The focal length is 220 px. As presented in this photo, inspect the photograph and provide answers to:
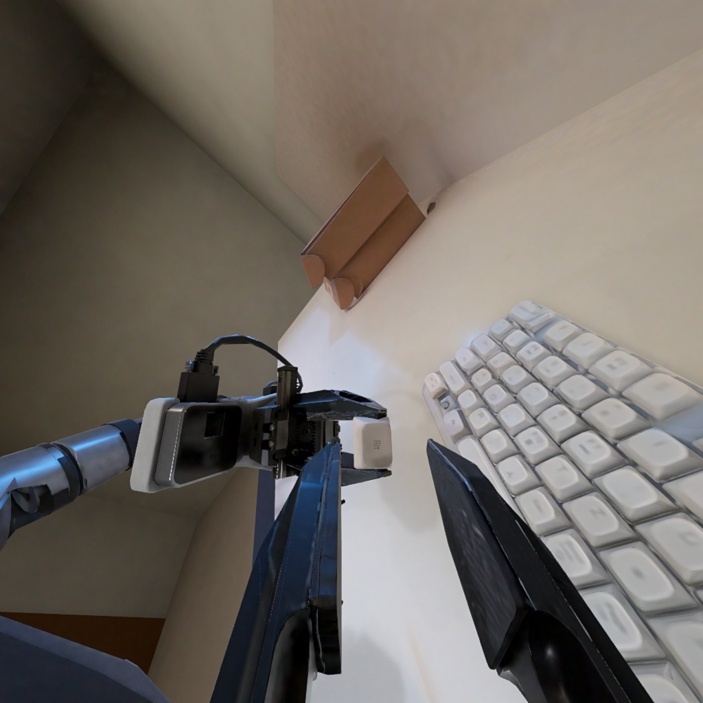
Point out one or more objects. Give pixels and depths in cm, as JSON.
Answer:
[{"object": "white keycap", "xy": [370, 448], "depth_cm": 10.0}, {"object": "brown cardboard box", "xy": [366, 196], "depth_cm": 46.5}]

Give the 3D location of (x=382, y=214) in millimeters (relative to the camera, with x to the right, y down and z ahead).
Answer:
(67, -299, 485)

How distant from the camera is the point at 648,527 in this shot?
0.089 meters

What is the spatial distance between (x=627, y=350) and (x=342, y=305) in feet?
1.647

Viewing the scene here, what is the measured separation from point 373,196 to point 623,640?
580 mm

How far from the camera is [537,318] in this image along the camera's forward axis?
0.573 feet

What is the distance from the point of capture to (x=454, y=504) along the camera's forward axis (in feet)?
0.211

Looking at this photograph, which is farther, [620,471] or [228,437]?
[228,437]

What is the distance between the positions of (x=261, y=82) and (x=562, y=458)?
3.738 ft

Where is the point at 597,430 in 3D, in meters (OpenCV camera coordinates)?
(0.131, 0.042, 0.118)

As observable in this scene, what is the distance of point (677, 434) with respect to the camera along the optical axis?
99 millimetres

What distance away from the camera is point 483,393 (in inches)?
6.75

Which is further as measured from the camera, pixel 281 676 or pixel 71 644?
pixel 71 644

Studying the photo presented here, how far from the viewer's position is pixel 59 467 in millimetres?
214

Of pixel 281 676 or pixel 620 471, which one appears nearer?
pixel 281 676

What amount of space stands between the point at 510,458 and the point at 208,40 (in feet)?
4.283

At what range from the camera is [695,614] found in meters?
0.075

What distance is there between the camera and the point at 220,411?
13.7 cm
